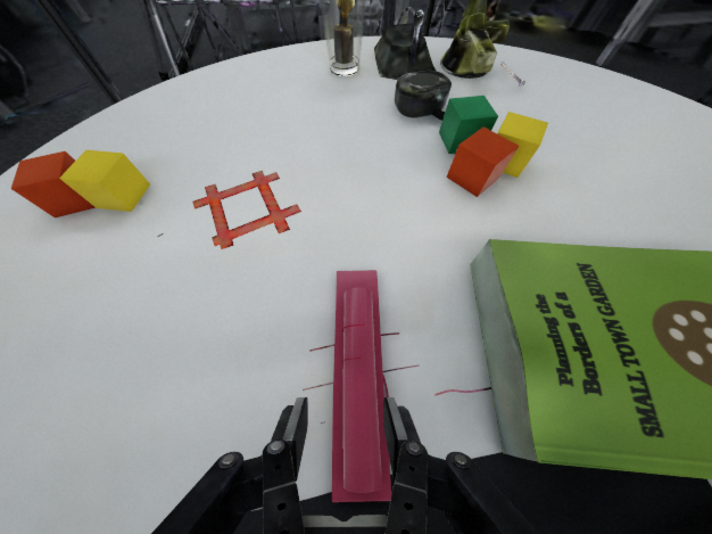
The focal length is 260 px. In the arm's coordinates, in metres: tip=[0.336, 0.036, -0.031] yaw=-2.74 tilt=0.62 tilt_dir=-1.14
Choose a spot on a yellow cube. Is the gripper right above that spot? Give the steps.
Yellow cube: pixel (97, 185)
Going straight down, the gripper lands at: (346, 409)
Gap right in the image ≈ -0.281 m
Gap up in the image ≈ 0.224 m
Image right, in the arm's axes = (cos(yaw), sin(yaw)) = (cos(-2.74), sin(-2.74)) = (-0.920, -0.391)
Image up, in the arm's axes = (-sin(yaw), cos(yaw)) = (0.391, -0.920)
Move = gap right · image right + gap up · image up = -0.281 · (-0.920, -0.391) + 0.224 · (0.391, -0.920) = (0.346, -0.096) m
New position = tip + move = (0.336, 0.036) + (0.346, -0.096) = (0.682, -0.060) m
Distance to move = √(0.346² + (-0.096)²) = 0.359 m
Lined up (within 0.02 m)? 0.359 ≥ 0.02, so no
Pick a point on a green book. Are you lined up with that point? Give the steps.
Green book: pixel (628, 353)
Going straight down, the gripper lands at: (346, 409)
Gap right in the image ≈ 0.208 m
Gap up in the image ≈ 0.037 m
Image right, in the arm's axes = (cos(yaw), sin(yaw)) = (cos(-2.74), sin(-2.74)) = (-0.920, -0.391)
Image up, in the arm's axes = (-sin(yaw), cos(yaw)) = (0.391, -0.920)
Move = gap right · image right + gap up · image up = 0.208 · (-0.920, -0.391) + 0.037 · (0.391, -0.920) = (-0.177, -0.115) m
New position = tip + move = (0.336, 0.036) + (-0.177, -0.115) = (0.159, -0.079) m
Distance to move = √((-0.177)² + (-0.115)²) = 0.211 m
Lined up (within 0.02 m)? 0.211 ≥ 0.02, so no
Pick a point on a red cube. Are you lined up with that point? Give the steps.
Red cube: pixel (43, 180)
Going straight down, the gripper lands at: (346, 409)
Gap right in the image ≈ -0.338 m
Gap up in the image ≈ 0.226 m
Image right, in the arm's axes = (cos(yaw), sin(yaw)) = (cos(-2.74), sin(-2.74)) = (-0.920, -0.391)
Image up, in the arm's axes = (-sin(yaw), cos(yaw)) = (0.391, -0.920)
Move = gap right · image right + gap up · image up = -0.338 · (-0.920, -0.391) + 0.226 · (0.391, -0.920) = (0.399, -0.076) m
New position = tip + move = (0.336, 0.036) + (0.399, -0.076) = (0.735, -0.040) m
Distance to move = √(0.399² + (-0.076)²) = 0.406 m
Lined up (within 0.02 m)? 0.406 ≥ 0.02, so no
